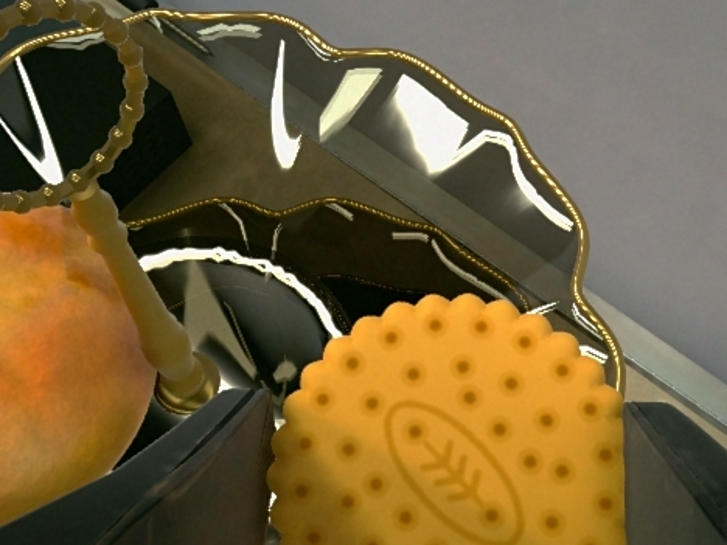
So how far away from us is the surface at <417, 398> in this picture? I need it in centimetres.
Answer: approx. 14.5 cm
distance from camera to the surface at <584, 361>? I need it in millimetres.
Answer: approx. 145 mm
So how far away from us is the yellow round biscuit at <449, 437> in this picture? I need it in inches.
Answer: approx. 5.6 in
